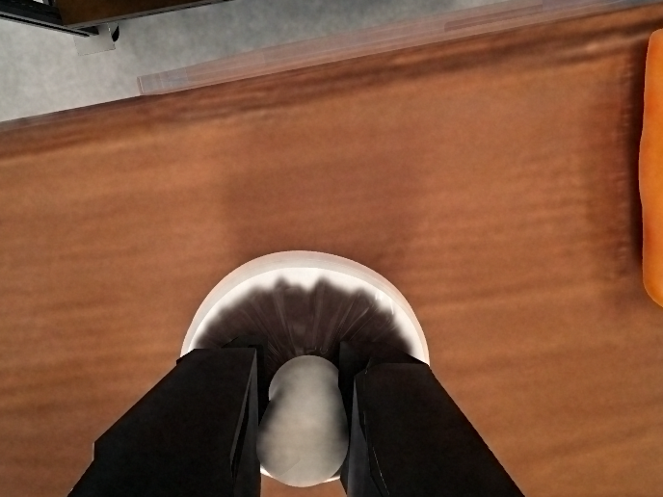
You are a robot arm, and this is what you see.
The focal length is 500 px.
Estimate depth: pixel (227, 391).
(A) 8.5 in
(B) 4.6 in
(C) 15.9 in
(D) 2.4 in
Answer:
D
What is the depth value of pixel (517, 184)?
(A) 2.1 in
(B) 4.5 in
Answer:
B
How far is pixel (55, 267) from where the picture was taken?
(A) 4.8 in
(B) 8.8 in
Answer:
A
